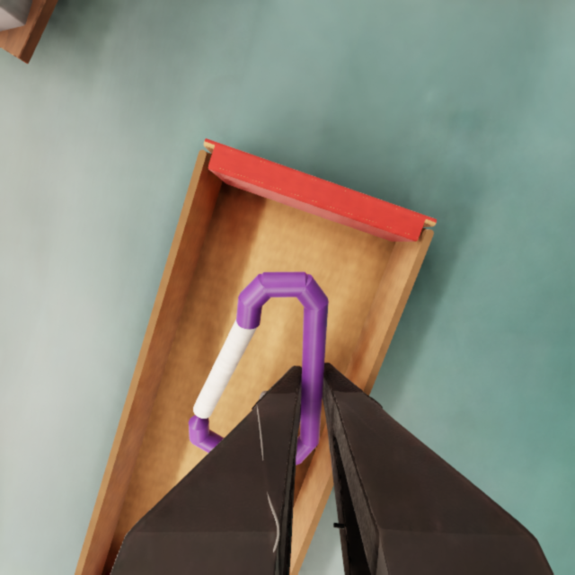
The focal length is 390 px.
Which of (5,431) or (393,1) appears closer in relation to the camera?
(393,1)

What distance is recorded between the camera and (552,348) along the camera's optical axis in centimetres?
16.1

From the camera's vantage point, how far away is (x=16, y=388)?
17.1cm

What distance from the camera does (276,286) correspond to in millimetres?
104

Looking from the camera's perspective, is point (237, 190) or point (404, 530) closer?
point (404, 530)

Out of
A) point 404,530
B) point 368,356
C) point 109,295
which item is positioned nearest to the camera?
point 404,530

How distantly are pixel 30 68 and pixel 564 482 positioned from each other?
0.914 feet

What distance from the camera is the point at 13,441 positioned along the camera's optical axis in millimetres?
175

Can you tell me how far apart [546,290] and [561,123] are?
64mm

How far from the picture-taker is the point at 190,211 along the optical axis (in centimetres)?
12.6

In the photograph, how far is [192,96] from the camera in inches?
5.93

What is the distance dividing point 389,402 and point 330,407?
6.1 cm

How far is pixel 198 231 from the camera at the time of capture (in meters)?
0.142

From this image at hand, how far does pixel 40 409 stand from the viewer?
17.2 centimetres

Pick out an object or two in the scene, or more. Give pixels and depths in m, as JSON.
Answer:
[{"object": "carabiner", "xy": [242, 333], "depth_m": 0.112}]

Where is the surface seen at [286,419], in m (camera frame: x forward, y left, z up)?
(0.097, 0.000, -0.033)

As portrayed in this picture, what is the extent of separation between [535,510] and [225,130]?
0.687 feet

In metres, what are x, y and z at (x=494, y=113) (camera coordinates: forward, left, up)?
(0.148, -0.079, 0.066)
